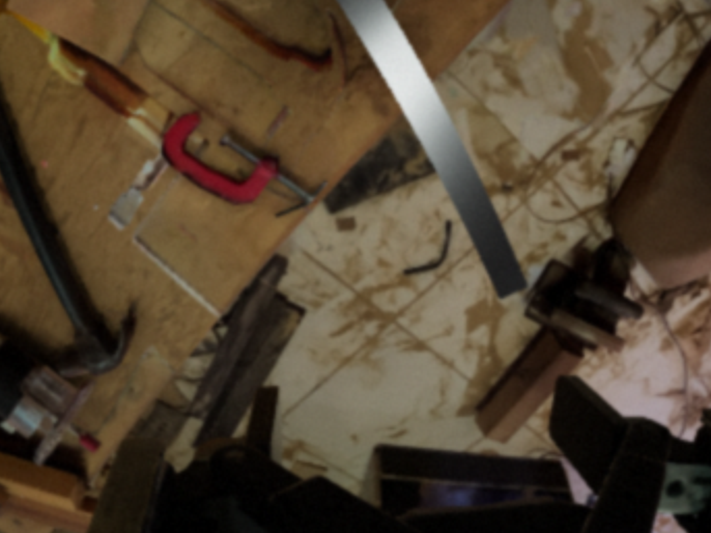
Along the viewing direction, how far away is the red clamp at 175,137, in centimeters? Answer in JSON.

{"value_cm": 35.2}

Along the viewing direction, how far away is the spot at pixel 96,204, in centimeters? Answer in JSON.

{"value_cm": 38.5}

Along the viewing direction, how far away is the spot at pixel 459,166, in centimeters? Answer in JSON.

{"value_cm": 37.0}

